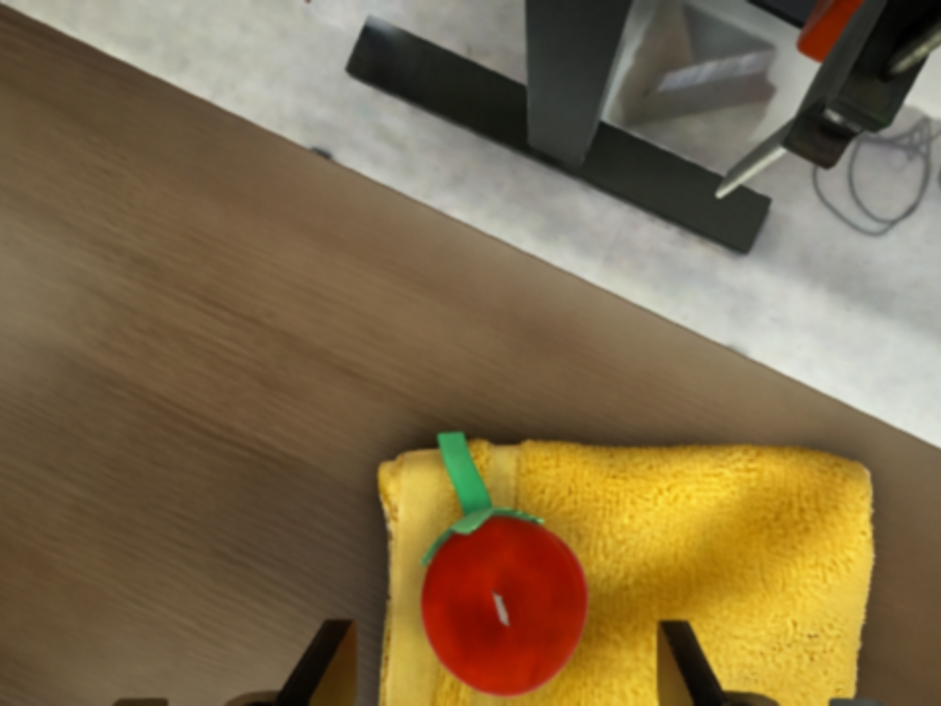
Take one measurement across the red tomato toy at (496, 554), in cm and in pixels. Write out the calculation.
True size ≈ 4.6 cm
Edge pixels: (423, 624), (537, 517)
Apparent size = √((537 - 423)² + (624 - 517)²) = 156 px
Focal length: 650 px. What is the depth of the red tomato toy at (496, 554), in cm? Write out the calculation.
Depth = focal length × true size / apparent size = 650 × 4.6 / 156 = 19.2 cm
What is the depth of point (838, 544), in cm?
21.4
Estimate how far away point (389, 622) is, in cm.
22.8
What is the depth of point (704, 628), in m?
0.22
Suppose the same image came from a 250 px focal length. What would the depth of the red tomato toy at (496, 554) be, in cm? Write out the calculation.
Depth = focal length × true size / apparent size = 250 × 4.6 / 156 = 7.4 cm
